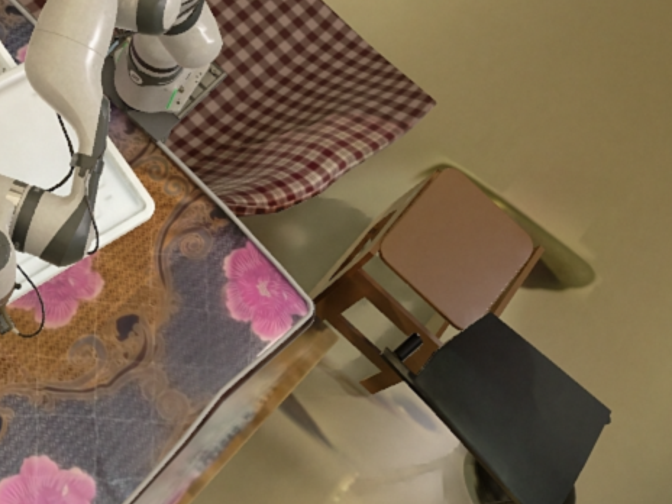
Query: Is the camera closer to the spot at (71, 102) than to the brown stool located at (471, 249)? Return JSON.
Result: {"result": true}
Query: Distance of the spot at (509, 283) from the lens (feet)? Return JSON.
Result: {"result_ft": 7.7}
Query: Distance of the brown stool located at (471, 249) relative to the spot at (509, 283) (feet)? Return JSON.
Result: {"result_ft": 0.4}
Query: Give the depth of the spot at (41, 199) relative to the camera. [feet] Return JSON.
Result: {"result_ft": 4.7}
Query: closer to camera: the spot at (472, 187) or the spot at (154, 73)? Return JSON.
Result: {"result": "spot at (154, 73)"}
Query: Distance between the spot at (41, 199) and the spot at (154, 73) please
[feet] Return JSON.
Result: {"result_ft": 2.2}
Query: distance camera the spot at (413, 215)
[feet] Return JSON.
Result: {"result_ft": 7.6}
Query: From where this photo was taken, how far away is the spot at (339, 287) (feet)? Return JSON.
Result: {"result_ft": 8.0}
